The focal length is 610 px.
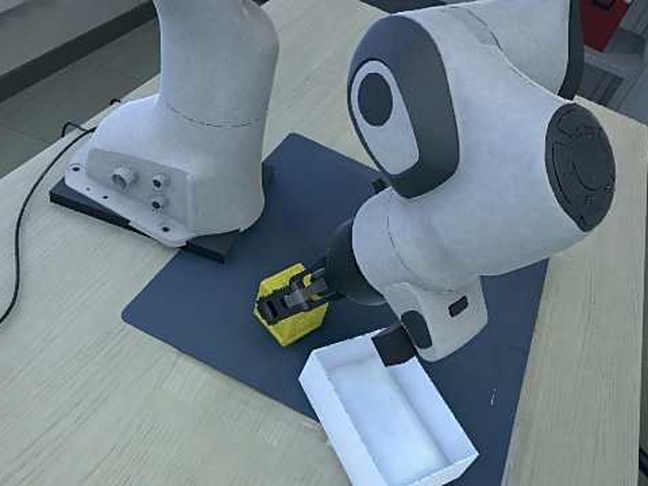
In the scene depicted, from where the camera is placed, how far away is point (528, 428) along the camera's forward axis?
62.3cm

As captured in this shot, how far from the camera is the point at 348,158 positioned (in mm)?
870

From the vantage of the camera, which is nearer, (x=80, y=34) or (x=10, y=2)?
(x=10, y=2)

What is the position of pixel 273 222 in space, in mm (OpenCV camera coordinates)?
(-61, -25, 747)

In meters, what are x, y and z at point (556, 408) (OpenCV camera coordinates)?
(0.249, 0.177, 0.649)

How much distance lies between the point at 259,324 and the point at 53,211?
26.2 centimetres

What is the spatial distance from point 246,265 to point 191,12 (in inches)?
11.03

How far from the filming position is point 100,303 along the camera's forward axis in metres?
0.615

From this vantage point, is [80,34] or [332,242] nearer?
[332,242]

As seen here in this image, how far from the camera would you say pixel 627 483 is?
1.980 feet

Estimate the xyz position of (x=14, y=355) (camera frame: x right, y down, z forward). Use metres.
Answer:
(-0.275, 0.100, 0.557)

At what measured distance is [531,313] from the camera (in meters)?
0.738

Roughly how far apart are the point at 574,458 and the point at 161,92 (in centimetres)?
55.4

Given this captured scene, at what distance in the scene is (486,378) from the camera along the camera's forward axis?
2.147 feet

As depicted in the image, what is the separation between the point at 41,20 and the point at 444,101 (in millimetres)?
1928

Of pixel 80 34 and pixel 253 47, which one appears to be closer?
pixel 253 47

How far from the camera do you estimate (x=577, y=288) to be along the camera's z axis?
791 millimetres

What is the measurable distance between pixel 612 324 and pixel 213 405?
0.503m

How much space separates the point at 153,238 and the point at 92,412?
0.692 ft

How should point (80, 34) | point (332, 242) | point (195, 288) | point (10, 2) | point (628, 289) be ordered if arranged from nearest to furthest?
point (332, 242) < point (195, 288) < point (628, 289) < point (10, 2) < point (80, 34)

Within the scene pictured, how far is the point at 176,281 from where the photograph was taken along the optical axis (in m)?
0.652

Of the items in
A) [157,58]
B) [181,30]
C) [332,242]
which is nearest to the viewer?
[332,242]

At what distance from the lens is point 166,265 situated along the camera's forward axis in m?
0.664
